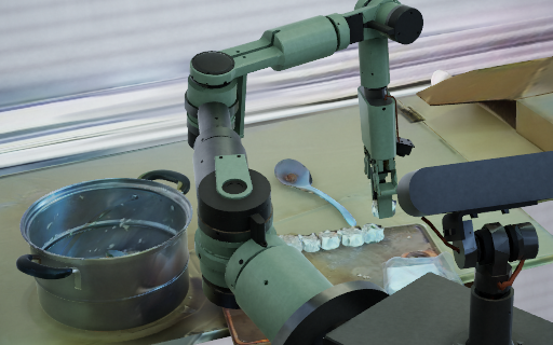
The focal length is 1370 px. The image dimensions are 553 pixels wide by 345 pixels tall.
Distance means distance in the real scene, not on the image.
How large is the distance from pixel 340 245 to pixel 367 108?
0.258 metres

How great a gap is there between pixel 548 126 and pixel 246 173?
1102 millimetres

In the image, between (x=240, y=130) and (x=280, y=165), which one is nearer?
(x=240, y=130)

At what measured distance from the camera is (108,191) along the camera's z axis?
2.207 meters

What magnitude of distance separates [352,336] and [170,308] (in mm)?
803

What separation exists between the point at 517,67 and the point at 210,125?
3.590 ft

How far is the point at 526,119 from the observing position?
8.564 ft

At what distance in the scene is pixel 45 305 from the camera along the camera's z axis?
2.081 metres

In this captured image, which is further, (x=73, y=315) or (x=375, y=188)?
(x=375, y=188)

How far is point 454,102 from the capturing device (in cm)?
263.0

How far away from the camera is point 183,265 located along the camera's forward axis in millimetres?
2091

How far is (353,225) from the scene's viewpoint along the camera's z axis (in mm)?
2335

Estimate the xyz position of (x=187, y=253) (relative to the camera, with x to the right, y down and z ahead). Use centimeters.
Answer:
(-13.8, 12.6, 211.4)

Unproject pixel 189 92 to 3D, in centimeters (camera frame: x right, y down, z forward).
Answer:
(-12.2, -11.3, 192.4)

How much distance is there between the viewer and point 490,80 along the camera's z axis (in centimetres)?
272.6

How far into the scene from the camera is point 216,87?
1905mm

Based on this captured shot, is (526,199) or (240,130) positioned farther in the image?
(240,130)
